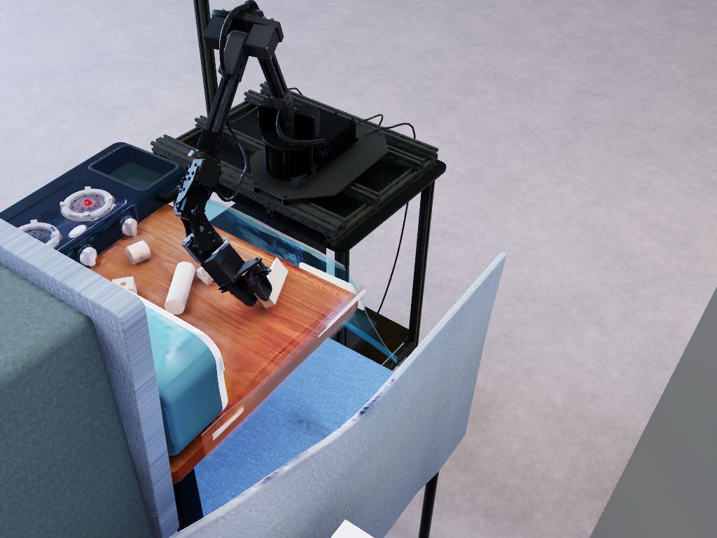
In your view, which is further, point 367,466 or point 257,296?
point 257,296

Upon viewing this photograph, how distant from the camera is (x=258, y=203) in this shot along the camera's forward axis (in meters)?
1.430

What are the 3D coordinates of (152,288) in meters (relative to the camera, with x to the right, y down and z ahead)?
(-0.322, 0.031, 1.193)

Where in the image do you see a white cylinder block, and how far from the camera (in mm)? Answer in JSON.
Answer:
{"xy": [178, 295], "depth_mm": 1140}

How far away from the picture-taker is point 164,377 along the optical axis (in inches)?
34.07

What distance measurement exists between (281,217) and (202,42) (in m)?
0.362

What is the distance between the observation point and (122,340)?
723 mm

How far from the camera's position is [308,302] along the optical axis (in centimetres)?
117.6

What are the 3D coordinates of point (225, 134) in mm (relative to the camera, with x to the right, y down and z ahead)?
(-269, -274, 1549)

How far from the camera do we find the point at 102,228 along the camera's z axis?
1243 millimetres

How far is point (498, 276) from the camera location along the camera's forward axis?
3.685ft

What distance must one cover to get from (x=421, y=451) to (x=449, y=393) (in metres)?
0.107

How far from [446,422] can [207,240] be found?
48.9 cm

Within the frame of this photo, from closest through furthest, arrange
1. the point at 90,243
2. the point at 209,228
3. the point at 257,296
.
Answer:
1. the point at 209,228
2. the point at 257,296
3. the point at 90,243

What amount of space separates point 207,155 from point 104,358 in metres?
0.375

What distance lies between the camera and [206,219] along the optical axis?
1.055m

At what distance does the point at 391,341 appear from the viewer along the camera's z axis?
6.029 ft

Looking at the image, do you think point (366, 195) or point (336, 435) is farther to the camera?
point (366, 195)
